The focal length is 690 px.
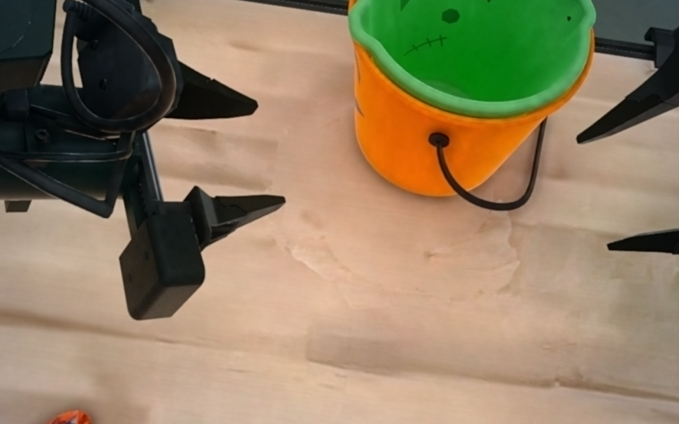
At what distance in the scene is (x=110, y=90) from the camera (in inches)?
12.09

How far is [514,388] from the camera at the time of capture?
0.512m

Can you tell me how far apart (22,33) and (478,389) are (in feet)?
1.287

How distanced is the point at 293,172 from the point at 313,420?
20.3cm

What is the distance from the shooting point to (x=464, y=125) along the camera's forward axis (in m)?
0.449

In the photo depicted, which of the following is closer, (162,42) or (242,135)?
(162,42)

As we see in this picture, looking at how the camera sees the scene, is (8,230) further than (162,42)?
Yes

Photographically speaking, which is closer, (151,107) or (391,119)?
(151,107)

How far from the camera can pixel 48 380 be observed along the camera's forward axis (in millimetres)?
481

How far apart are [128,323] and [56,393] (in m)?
0.067

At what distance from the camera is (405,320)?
0.528 m

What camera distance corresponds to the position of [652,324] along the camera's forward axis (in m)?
0.547

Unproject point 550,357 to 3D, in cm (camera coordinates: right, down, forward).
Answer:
(16.0, 11.1, 52.6)

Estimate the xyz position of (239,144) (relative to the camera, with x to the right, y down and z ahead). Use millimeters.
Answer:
(-84, -57, 585)

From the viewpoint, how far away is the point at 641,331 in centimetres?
54.3

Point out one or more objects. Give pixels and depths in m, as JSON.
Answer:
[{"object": "orange halloween bucket", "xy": [444, 147], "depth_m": 0.491}]

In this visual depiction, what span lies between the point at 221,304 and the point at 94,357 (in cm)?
9.6

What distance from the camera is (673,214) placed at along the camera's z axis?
0.596 m
